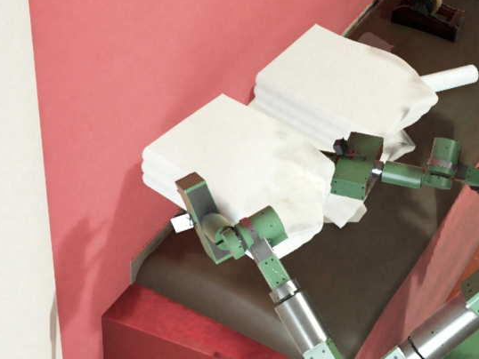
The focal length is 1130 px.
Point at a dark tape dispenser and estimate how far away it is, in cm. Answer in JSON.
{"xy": [431, 24], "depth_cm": 312.9}
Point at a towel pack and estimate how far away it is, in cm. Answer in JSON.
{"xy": [313, 70], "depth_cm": 264.3}
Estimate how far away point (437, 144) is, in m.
2.242
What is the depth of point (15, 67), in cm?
157.1
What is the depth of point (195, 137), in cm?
223.2
